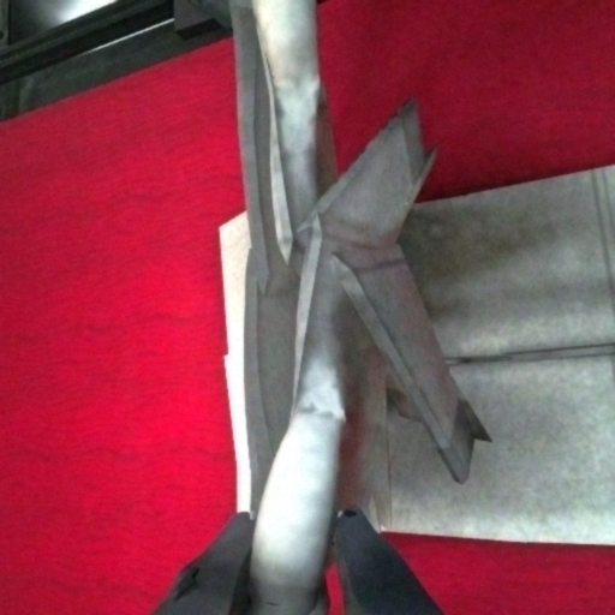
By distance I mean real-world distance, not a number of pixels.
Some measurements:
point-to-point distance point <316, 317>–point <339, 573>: 54 mm
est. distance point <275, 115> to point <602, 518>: 212 mm
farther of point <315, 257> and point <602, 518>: point <602, 518>
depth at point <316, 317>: 127 mm
